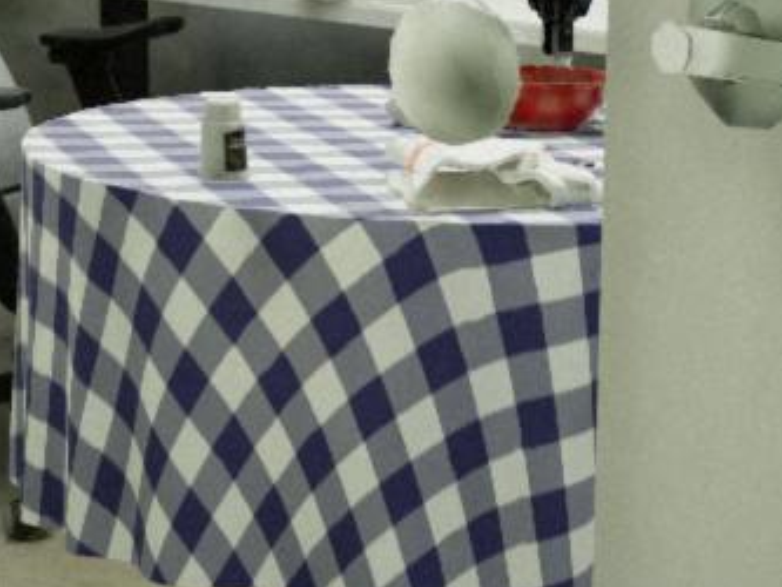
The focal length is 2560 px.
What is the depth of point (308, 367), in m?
2.20
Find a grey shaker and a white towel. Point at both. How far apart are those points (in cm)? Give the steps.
Grey shaker: pixel (224, 144), depth ~ 231.7 cm
White towel: pixel (545, 181), depth ~ 223.0 cm
Difference across the image ~ 30.1 cm
Depth difference = 231.7 - 223.0 = 8.7 cm
Distance = sqrt(difference across the image**2 + depth difference**2) = sqrt(30.1**2 + 8.7**2) = 31.3 cm
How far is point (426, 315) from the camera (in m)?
2.18
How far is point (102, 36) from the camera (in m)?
4.08
